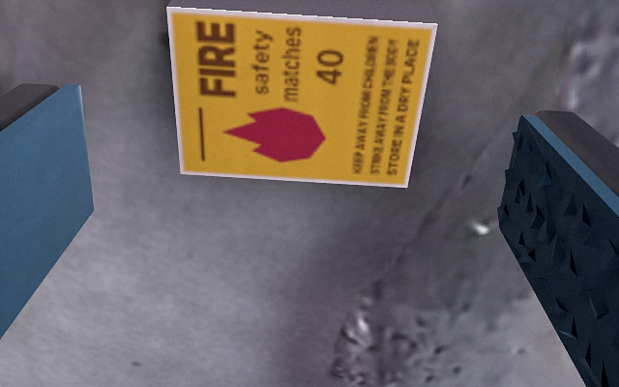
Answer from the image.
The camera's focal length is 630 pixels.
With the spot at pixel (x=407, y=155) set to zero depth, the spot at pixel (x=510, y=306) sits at 50 mm.
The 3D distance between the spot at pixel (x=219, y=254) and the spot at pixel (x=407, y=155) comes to 65 mm.
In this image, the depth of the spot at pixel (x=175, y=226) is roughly 162 mm.
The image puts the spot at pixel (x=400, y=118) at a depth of 123 mm.
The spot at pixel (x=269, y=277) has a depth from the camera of 173 mm.
